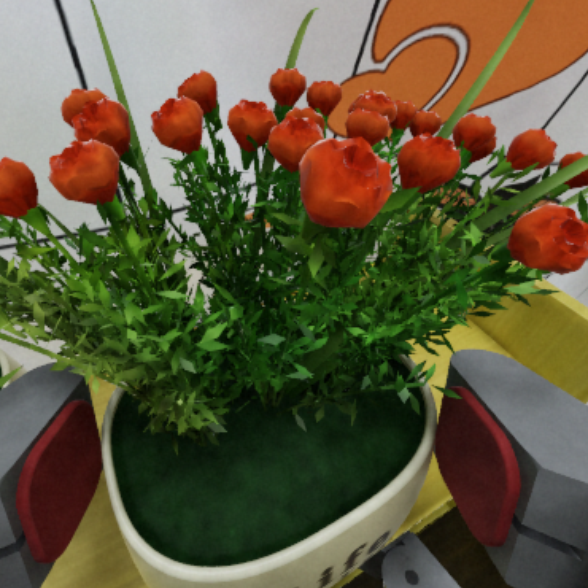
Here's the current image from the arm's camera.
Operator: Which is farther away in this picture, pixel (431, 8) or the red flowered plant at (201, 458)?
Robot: It's pixel (431, 8).
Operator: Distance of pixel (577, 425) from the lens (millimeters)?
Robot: Maybe 92 mm.
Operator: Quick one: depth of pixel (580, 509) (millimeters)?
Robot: It's roughly 80 mm from the lens.
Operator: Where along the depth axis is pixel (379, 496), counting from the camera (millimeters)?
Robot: Approximately 105 mm.
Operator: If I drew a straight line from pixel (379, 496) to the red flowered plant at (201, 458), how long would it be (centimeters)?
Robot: 5.1 cm or so.
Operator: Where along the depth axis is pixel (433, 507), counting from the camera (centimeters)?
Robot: The depth is 17.5 cm.
